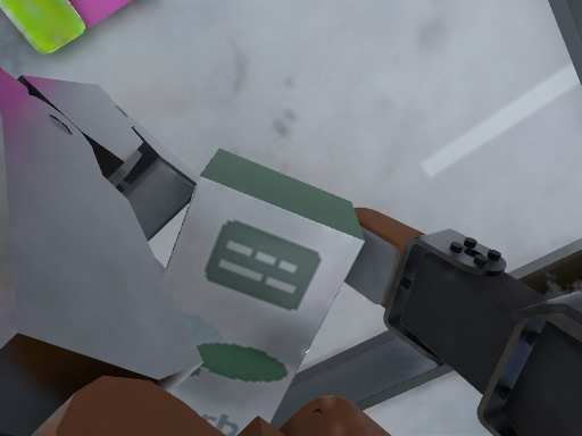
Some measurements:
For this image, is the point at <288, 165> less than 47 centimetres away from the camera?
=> yep
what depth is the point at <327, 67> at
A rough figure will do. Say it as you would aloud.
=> twenty-three centimetres
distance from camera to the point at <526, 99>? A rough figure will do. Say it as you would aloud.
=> twenty-four centimetres
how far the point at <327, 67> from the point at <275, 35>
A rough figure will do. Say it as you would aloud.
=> three centimetres
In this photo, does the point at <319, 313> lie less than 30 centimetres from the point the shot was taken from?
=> yep
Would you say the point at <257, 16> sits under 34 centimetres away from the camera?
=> yep
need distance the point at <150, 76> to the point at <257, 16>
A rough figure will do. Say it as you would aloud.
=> six centimetres
